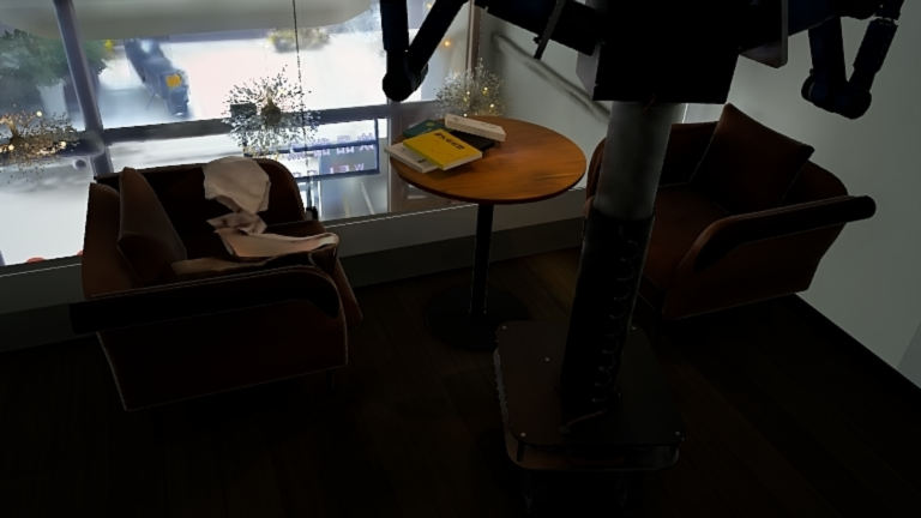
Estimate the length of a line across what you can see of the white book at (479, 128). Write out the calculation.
Real size ~ 22.5 cm
Edges: (445, 119), (505, 135)
Apparent size = sqrt((505 - 445)**2 + (135 - 119)**2) = 62 px
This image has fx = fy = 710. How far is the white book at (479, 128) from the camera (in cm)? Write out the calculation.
Depth = focal length * real size / apparent size = 710 * 22.5 / 62 = 257.7 cm
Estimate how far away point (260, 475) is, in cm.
219.6
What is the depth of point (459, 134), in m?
2.534
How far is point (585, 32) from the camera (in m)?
1.441
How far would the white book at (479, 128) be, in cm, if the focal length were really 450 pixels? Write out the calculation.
Depth = focal length * real size / apparent size = 450 * 22.5 / 62 = 163.3 cm
